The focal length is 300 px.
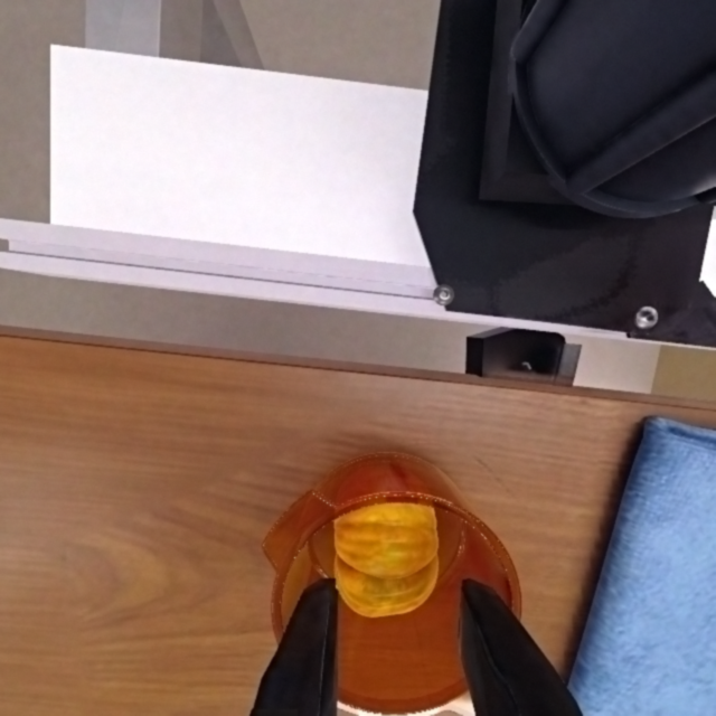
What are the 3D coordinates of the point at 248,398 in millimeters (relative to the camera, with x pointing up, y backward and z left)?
(-19, -136, 50)

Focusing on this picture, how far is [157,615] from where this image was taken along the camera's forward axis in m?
0.147

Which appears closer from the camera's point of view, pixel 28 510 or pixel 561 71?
pixel 561 71

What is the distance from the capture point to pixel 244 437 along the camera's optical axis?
0.453ft

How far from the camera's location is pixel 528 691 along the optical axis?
69 mm

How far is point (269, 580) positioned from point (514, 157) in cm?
20.3

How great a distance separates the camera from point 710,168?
0.248 feet

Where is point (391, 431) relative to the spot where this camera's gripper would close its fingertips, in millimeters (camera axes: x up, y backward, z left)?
(53, -34, -2)

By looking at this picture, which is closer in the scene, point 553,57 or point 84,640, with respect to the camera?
point 553,57

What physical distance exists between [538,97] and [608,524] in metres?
0.179

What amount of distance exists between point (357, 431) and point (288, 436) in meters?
0.032

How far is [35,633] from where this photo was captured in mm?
148

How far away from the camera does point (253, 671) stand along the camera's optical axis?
15.1 cm

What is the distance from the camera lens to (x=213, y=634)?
0.149 metres

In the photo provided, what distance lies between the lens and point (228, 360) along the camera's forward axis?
134 mm

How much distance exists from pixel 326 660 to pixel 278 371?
96 mm

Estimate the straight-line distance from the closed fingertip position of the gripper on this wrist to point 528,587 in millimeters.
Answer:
87

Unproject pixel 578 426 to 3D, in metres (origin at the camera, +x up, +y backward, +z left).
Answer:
(-0.032, -0.138, -0.102)

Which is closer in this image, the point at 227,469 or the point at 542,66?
the point at 542,66

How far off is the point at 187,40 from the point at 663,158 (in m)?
0.254

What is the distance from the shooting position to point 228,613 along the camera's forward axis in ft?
0.484

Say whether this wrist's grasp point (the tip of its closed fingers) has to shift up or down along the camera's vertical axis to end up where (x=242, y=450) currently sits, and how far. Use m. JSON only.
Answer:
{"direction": "up", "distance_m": 0.044}

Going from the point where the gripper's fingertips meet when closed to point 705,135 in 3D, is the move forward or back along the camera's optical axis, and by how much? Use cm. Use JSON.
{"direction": "back", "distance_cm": 3.6}

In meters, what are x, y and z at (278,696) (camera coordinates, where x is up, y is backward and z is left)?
(-0.077, -0.068, 0.018)

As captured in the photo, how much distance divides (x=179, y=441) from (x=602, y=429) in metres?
0.195
